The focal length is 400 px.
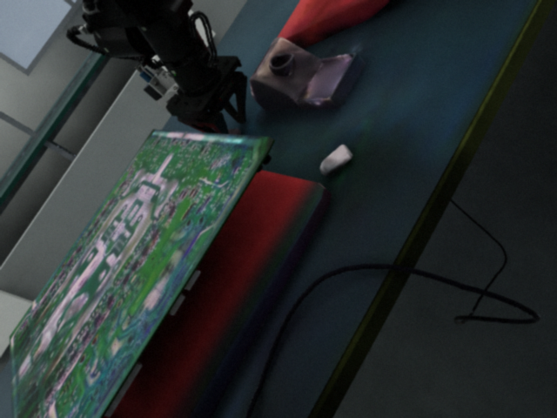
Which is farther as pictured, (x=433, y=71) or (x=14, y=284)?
(x=14, y=284)

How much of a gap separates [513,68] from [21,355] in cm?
60.8

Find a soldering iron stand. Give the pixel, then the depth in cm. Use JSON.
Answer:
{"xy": [284, 86], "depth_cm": 49.5}

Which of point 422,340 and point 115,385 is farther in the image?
point 422,340

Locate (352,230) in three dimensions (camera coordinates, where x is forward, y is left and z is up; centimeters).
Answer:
(34.6, -6.4, -1.8)

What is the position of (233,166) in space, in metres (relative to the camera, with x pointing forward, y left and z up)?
(0.368, 0.041, 0.039)

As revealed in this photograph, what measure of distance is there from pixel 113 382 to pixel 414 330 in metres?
0.931

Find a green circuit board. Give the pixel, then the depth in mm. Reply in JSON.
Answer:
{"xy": [90, 306], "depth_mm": 424}

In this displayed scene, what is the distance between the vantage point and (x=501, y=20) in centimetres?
34.8

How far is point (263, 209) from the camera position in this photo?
42.9cm

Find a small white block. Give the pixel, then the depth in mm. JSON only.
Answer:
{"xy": [342, 155], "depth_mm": 386}

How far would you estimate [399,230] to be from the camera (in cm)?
31.2

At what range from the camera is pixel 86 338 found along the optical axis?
0.388 metres

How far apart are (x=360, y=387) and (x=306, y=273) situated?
885mm

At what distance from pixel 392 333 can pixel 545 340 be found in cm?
36.8

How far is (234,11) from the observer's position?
938 millimetres

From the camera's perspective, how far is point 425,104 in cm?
36.2

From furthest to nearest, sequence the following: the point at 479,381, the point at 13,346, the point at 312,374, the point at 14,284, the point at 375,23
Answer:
the point at 479,381
the point at 14,284
the point at 13,346
the point at 375,23
the point at 312,374

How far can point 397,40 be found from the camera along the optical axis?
1.450 ft

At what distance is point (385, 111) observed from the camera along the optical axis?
1.294 feet
